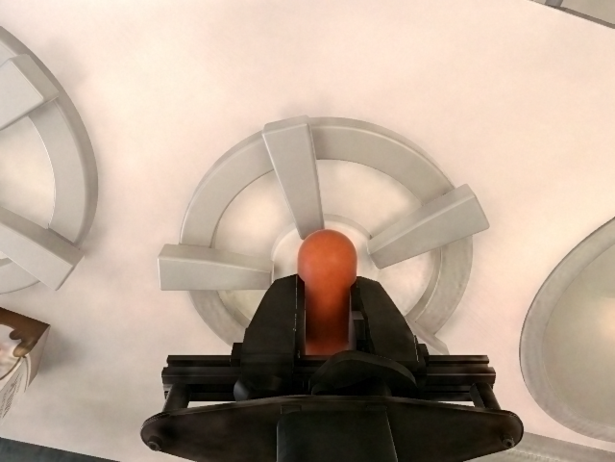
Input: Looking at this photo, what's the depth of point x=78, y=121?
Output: 197 mm
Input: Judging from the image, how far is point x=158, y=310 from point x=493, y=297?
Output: 164 mm
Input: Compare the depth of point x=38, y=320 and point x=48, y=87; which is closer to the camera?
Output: point x=48, y=87
